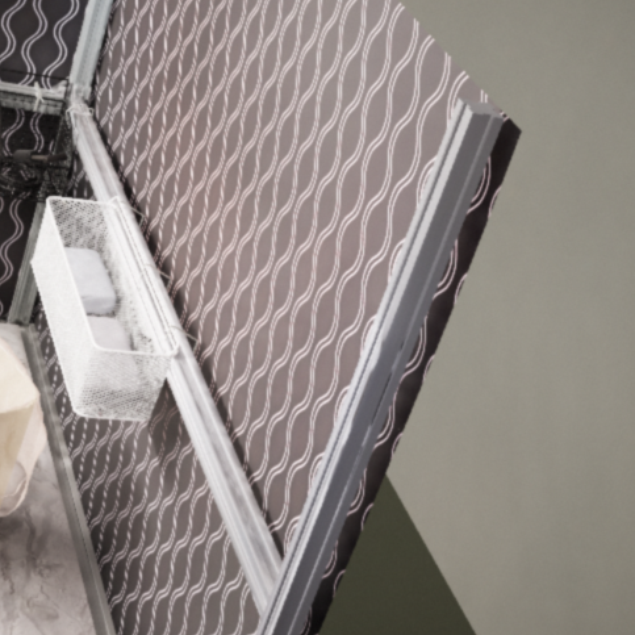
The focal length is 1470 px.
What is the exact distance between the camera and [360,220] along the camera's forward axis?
1.412 metres

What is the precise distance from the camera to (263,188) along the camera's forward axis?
5.493 feet

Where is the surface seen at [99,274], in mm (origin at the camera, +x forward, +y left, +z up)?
(1987, 294, 59)

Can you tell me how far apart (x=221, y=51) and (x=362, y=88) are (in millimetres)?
473

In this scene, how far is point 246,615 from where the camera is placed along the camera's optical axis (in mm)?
1553

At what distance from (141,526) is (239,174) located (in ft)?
1.598

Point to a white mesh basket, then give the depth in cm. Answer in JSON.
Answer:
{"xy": [47, 249], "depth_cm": 196.7}

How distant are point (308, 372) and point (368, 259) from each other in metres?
0.160

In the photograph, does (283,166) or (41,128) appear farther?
(41,128)

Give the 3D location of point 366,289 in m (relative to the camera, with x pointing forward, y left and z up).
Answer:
(1.383, -0.046, 0.026)

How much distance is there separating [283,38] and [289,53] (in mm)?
34

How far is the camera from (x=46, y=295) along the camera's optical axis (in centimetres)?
194.5

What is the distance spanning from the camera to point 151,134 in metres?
2.091

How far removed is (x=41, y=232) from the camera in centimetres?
201.2

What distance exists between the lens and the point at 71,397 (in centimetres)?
177.5

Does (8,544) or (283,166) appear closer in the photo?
(283,166)

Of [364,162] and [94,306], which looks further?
[94,306]

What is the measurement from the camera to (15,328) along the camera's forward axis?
8.104 ft
